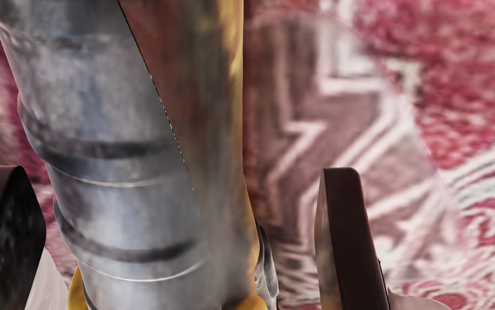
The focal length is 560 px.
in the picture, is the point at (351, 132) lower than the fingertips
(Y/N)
N.
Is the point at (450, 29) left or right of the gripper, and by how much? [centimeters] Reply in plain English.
Seen from the wrist camera, the point at (450, 29) is offset from the fingertips by 5.1 cm to the right.
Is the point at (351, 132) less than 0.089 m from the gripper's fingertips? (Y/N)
Y
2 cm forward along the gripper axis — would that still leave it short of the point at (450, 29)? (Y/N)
N
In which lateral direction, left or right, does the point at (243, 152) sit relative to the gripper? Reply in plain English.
The lateral correction needed for the point at (243, 152) is to the right.
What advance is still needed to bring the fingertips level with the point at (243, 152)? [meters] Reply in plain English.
Depth-wise, along the approach, the point at (243, 152) lies in front of the fingers by 0.016 m.
